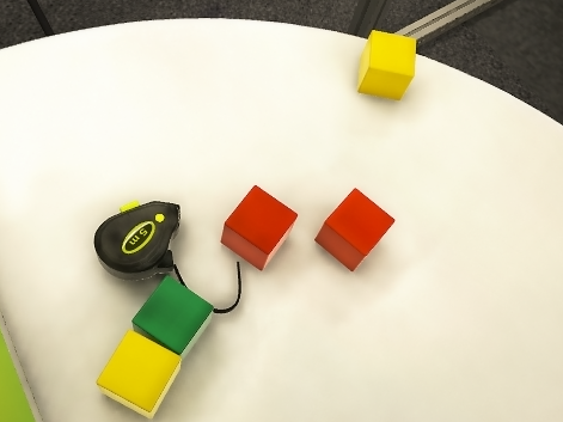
depth to the spot at pixel x=8, y=211 = 635 millimetres
depth of the green cube @ x=157, y=318 = 567 millimetres
depth to the yellow cube @ x=390, y=56 = 711 millimetres
camera depth of the spot at pixel x=44, y=232 = 632 millimetres
the spot at pixel x=342, y=365 camera range = 627 millimetres
the spot at pixel x=0, y=167 observed depth = 650 millimetres
